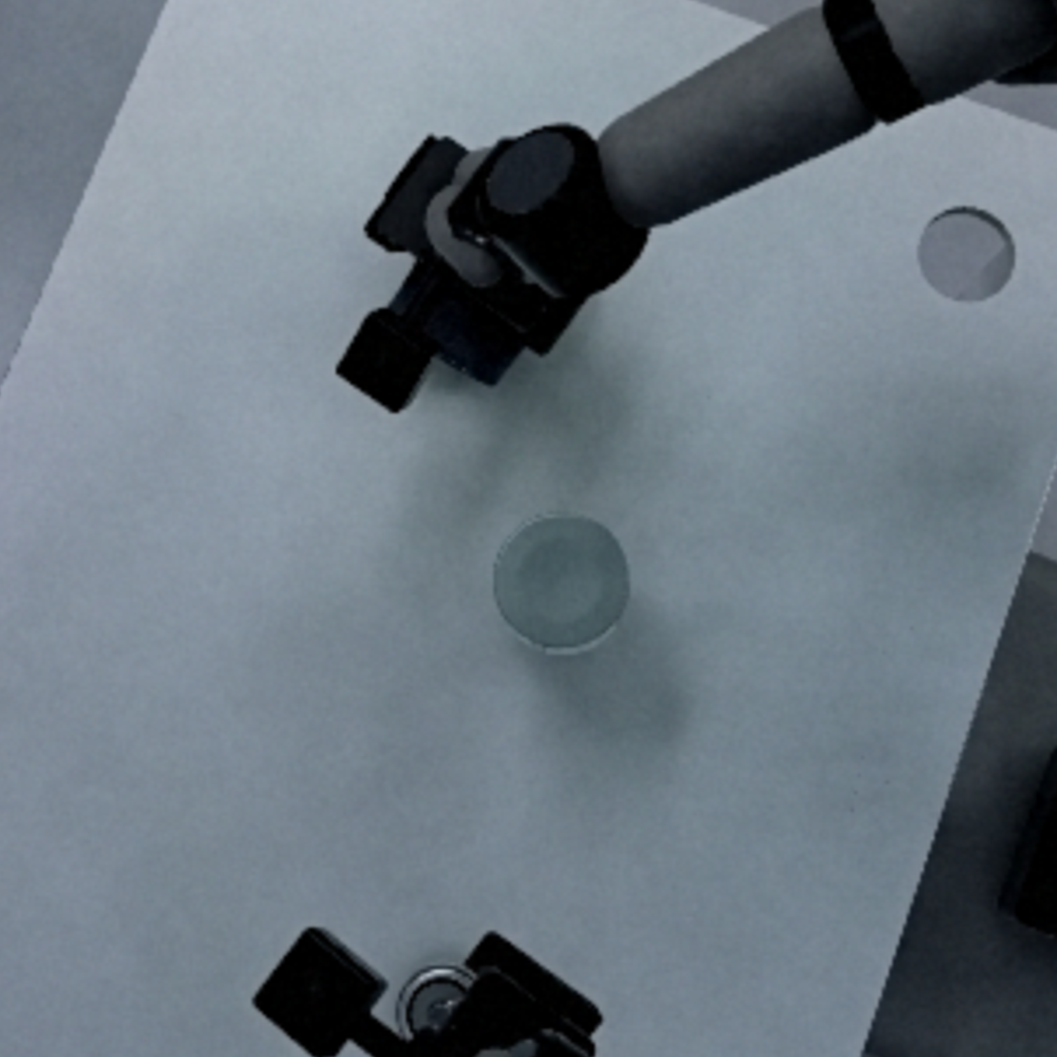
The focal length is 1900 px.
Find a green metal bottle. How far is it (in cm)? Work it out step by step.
Position in the image: (537, 589)
Opposite edges: (561, 511), (561, 654)
Size in the image = 654 - 511 = 143 px
Real size ≈ 7.5 cm
Depth = focal length · real size / size in the image = 1900 · 7.5 / 143 = 99.7 cm
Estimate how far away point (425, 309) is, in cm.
100.5
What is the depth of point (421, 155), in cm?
105.7
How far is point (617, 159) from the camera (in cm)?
84.4
